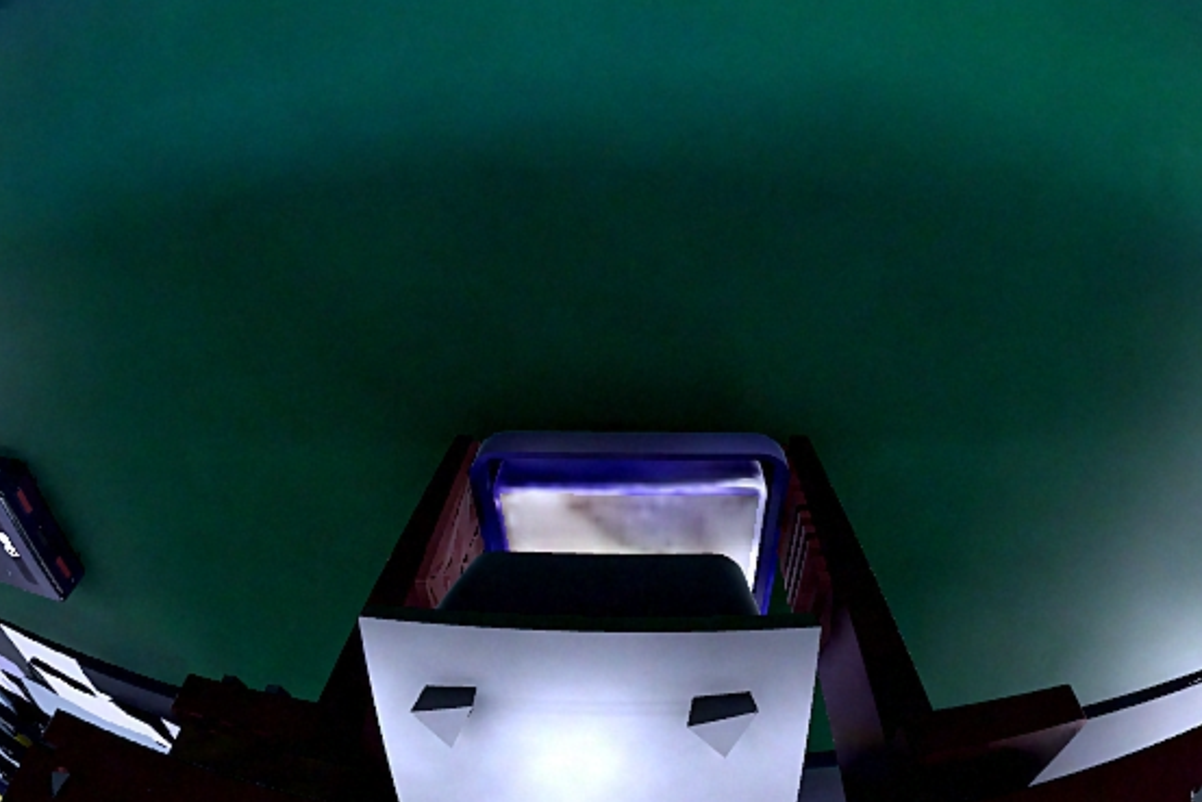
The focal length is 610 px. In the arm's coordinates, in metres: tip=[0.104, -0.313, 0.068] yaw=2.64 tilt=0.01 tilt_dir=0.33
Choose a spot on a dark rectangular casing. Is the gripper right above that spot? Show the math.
Dark rectangular casing: pixel (77, 568)
Where the gripper would land: (632, 447)
Offset right in the image ≈ -0.247 m
Offset up in the image ≈ -0.066 m
Image right, in the arm's axes = (cos(yaw), sin(yaw)) = (cos(2.64), sin(2.64)) = (-0.877, 0.481)
Image up, in the arm's axes = (-sin(yaw), cos(yaw)) = (-0.481, -0.877)
Move = offset right * image right + offset up * image up = -0.247 * (-0.877, 0.481) + (-0.066) * (-0.481, -0.877) = (0.248, -0.061) m
Target = tip + move = (0.104, -0.313) + (0.248, -0.061) = (0.352, -0.374) m
Length of the move = sqrt(0.248^2 + (-0.061)^2) = 0.255 m
Lined up (within 0.02 m)? 0.255 >= 0.02, so no
